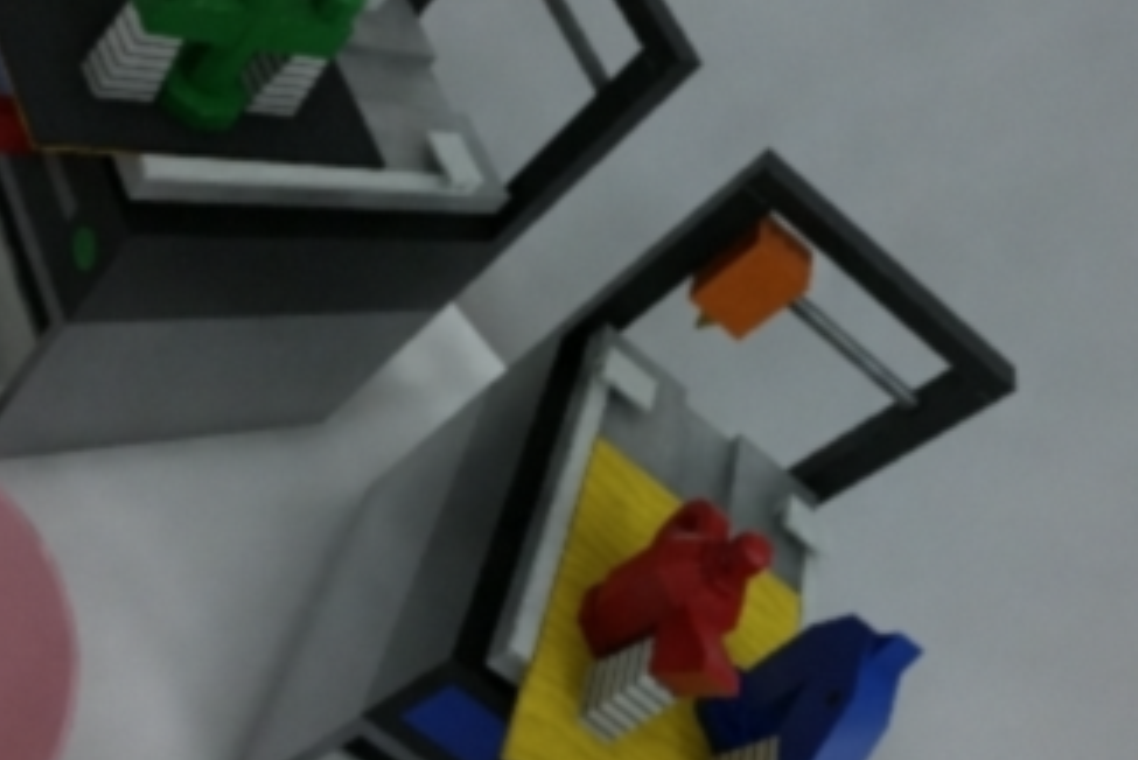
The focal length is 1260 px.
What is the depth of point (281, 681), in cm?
49.9
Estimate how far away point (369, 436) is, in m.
0.616
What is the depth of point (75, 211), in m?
0.407
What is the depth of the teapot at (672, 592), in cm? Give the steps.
Real size ≈ 4.0 cm
Edge pixels: (606, 576), (742, 610)
Apparent size = √((742 − 606)² + (610 − 576)²) = 140 px
Distance = focal length × real size / apparent size = 1260 × 4.0 / 140 = 36.0 cm
